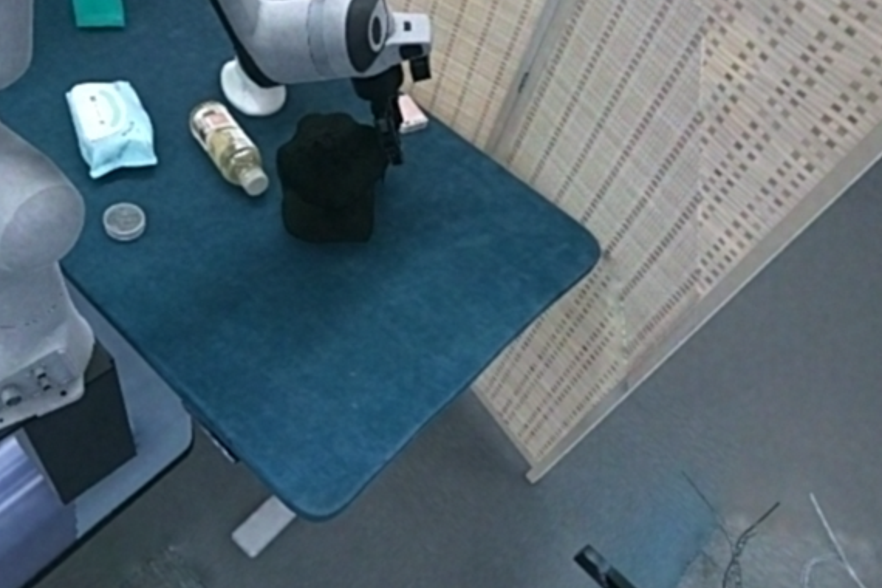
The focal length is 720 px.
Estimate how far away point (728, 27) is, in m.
0.926
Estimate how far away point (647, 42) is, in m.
1.036
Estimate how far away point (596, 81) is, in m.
1.140
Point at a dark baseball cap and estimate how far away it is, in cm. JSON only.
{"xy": [319, 197], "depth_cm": 114.9}
